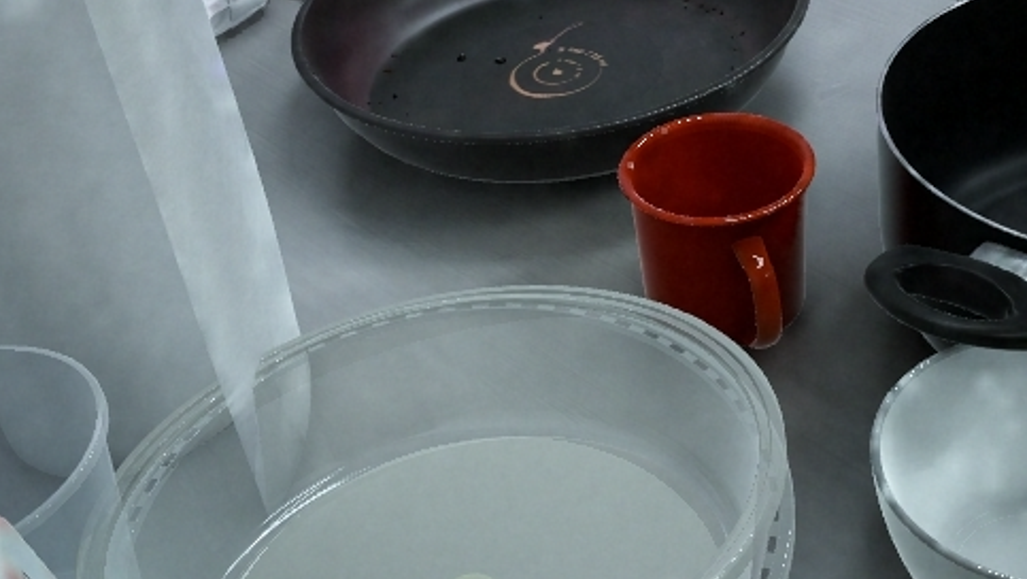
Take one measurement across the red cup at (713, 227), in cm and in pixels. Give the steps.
Actual size ~ 8.1 cm
Opposite edges: (633, 221), (805, 235)
Size in the image = sqrt((805 - 633)**2 + (235 - 221)**2) = 173 px
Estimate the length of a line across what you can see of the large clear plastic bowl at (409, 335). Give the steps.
Actual size ~ 12.0 cm
Opposite edges: (253, 384), (524, 306)
Size in the image = sqrt((524 - 253)**2 + (384 - 306)**2) = 282 px
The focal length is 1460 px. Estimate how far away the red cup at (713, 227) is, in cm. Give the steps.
Depth = focal length * actual size / size in the image = 1460 * 8.1 / 173 = 68.4 cm
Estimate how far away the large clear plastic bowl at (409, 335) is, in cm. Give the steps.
Depth = focal length * actual size / size in the image = 1460 * 12.0 / 282 = 62.1 cm
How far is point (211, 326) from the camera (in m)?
0.578
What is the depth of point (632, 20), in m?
0.950
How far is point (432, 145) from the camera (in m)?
0.780
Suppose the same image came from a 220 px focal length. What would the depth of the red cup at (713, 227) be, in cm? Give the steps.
Depth = focal length * actual size / size in the image = 220 * 8.1 / 173 = 10.3 cm
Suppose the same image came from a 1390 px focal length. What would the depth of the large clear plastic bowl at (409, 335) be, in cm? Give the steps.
Depth = focal length * actual size / size in the image = 1390 * 12.0 / 282 = 59.1 cm
